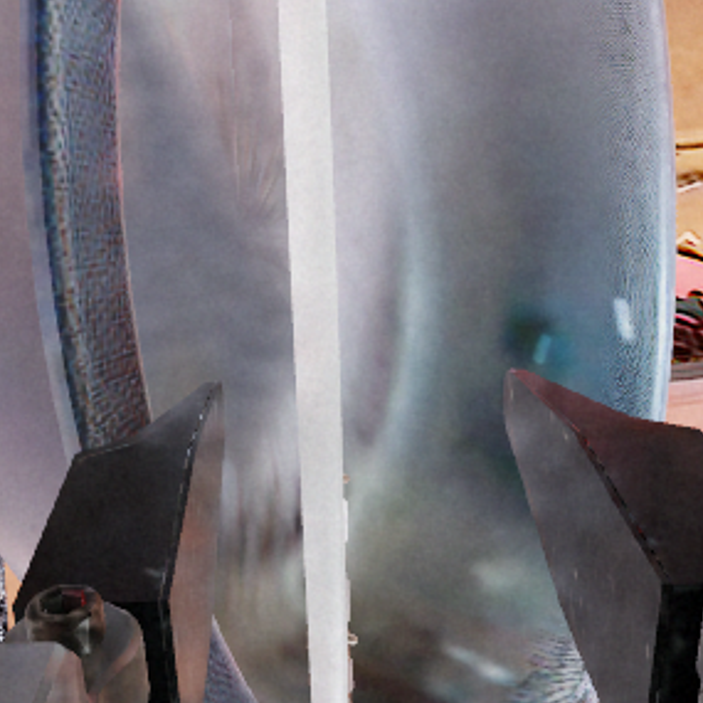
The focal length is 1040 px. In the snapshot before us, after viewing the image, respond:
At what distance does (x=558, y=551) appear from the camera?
10.9cm

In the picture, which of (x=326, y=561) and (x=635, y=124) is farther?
(x=635, y=124)

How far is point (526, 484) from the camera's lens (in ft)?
0.41

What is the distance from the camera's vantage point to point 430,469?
1.484 feet

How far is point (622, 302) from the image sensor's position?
462 millimetres

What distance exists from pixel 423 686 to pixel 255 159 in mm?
194

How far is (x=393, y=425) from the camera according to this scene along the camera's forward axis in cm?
45.0

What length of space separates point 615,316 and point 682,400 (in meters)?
0.54

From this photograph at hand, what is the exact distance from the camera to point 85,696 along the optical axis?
6.2 cm

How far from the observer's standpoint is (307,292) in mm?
113

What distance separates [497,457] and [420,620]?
89 millimetres

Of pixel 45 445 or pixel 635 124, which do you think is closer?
pixel 45 445

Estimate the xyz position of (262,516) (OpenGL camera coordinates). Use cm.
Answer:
(-3.2, -5.9, -36.8)

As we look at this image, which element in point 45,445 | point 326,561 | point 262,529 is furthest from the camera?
point 262,529

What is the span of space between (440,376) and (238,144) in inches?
6.23

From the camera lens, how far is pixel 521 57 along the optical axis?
452mm

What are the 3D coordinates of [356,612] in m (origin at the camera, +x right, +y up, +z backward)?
(0.002, -0.100, -0.394)

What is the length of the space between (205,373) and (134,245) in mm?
52

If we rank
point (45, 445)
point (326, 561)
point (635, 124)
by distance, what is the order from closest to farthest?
point (326, 561), point (45, 445), point (635, 124)

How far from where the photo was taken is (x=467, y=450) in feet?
1.50

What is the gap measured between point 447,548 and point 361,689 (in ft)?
0.30

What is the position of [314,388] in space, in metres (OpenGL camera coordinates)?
(-0.004, -0.004, -0.116)

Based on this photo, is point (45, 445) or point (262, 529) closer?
point (45, 445)
